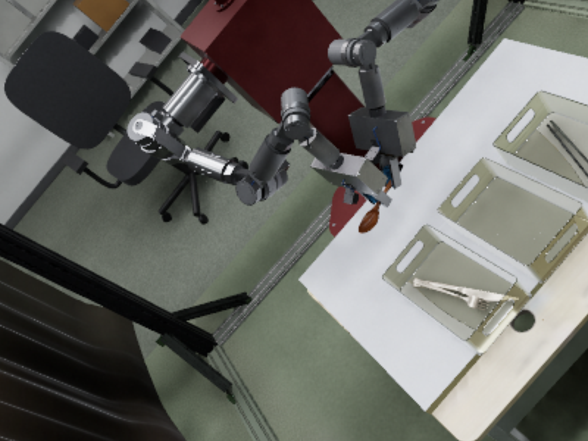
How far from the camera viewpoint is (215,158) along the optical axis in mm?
1488

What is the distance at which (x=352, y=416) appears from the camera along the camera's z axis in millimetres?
2045

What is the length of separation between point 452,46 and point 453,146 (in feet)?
4.505

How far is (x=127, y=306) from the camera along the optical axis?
231.9cm

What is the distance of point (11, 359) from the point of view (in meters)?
2.208

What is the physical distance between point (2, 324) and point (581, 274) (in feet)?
6.729

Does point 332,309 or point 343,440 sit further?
point 343,440

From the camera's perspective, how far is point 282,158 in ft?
4.255

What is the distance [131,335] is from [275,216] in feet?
3.033

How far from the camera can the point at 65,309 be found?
2.863 metres

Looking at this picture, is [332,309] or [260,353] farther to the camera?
[260,353]

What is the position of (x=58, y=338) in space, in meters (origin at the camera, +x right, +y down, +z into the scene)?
(-0.998, 0.500, 2.549)

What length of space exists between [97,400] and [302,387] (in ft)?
2.653

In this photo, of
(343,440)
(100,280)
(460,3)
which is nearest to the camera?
(343,440)

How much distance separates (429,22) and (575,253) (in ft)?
6.469

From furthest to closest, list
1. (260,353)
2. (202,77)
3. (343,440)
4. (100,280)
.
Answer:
(260,353) → (100,280) → (343,440) → (202,77)

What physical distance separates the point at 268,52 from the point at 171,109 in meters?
0.270

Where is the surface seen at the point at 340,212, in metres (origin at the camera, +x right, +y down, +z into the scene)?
(0.155, -0.027, 2.126)

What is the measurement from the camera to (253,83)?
1.493 metres

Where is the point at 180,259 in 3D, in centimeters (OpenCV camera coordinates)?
(-58.9, 20.1, 315.1)

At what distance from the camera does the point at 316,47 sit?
153.4cm

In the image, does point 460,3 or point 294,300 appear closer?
point 294,300

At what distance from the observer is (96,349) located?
272.5 cm
